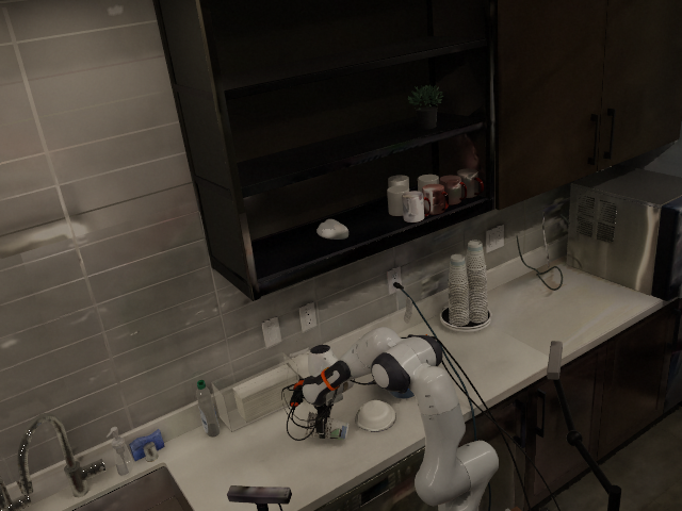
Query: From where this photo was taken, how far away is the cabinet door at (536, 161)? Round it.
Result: 2.6m
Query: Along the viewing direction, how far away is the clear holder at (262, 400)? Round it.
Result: 2.4m
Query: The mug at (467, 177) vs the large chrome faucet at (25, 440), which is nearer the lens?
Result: the large chrome faucet
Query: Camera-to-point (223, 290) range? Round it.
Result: 2.4m
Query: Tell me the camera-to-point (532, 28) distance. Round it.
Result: 2.3m
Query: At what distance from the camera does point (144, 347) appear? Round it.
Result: 2.3m
